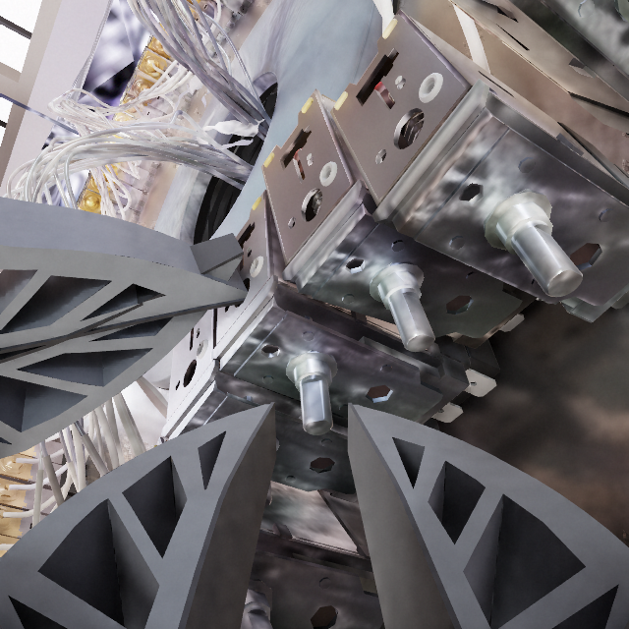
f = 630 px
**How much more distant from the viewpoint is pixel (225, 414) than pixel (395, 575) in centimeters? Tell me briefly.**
Close to 5.1 centimetres.

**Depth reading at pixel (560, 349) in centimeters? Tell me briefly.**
Roughly 14.4 centimetres.

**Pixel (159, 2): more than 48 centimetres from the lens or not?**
no

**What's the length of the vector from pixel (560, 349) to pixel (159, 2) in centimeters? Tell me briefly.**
Just about 24.8 centimetres.

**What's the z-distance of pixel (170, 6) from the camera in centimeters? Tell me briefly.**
Close to 29.1 centimetres.

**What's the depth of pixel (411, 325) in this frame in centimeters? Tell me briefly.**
11.0 centimetres from the camera.

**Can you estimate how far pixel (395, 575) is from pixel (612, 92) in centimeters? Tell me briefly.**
Looks like 8.9 centimetres.

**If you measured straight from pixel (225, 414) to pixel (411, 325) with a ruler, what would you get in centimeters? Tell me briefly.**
approx 4.6 centimetres

